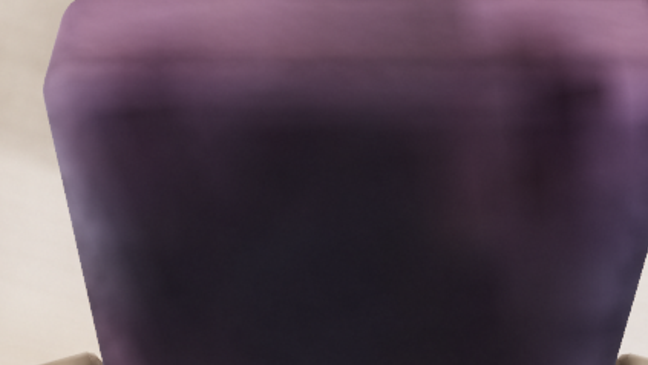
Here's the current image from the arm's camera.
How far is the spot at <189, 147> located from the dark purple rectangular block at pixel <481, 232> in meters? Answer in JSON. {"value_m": 0.032}
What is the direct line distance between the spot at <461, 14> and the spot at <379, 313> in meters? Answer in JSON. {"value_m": 0.035}
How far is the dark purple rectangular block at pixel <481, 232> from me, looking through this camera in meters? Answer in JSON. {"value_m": 0.120}
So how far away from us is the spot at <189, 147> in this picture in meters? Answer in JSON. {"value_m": 0.112}
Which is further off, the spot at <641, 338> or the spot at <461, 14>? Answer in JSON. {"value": "spot at <641, 338>"}
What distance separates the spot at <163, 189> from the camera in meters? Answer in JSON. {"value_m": 0.116}
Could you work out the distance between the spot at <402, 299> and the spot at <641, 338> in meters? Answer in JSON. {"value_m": 0.114}
